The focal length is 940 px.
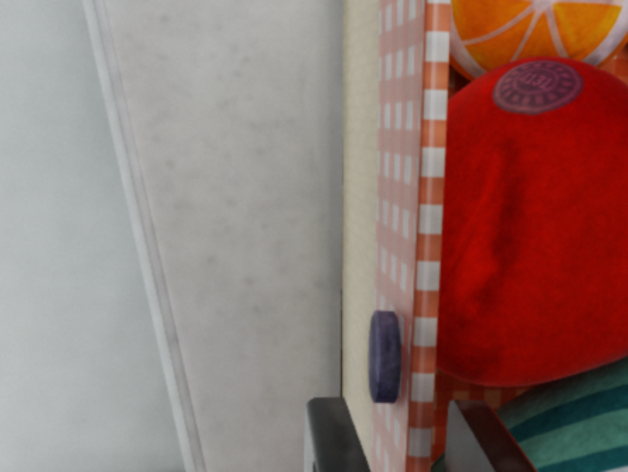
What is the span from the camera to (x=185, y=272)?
0.265 m

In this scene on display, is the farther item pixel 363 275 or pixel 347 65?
pixel 347 65

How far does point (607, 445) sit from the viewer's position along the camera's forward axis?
0.705 ft

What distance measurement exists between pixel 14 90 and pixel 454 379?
224 mm

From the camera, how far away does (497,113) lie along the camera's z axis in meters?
0.215

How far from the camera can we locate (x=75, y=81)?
1.312 feet

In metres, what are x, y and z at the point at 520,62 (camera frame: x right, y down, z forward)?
(0.049, -0.041, 0.228)

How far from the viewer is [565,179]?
20.2 centimetres

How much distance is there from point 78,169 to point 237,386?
0.170 meters

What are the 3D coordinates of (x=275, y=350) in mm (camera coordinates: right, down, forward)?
(-11, 33, 276)

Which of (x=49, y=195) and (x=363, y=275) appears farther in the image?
(x=49, y=195)

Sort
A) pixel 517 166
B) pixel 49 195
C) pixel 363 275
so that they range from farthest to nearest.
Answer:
pixel 49 195 → pixel 363 275 → pixel 517 166

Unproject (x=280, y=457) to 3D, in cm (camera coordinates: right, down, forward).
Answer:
(-1.0, 6.5, 28.1)

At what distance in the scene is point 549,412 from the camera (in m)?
0.226

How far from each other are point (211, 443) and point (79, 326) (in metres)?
0.160

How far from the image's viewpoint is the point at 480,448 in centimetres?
14.9

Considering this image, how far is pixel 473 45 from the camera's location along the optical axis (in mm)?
248

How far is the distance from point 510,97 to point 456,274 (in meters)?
0.042

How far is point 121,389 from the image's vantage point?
42.3cm

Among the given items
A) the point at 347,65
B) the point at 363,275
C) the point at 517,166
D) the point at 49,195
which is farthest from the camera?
the point at 49,195

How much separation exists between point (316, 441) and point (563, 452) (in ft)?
0.290

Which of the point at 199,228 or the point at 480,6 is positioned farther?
the point at 199,228

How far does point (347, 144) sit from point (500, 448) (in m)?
0.132
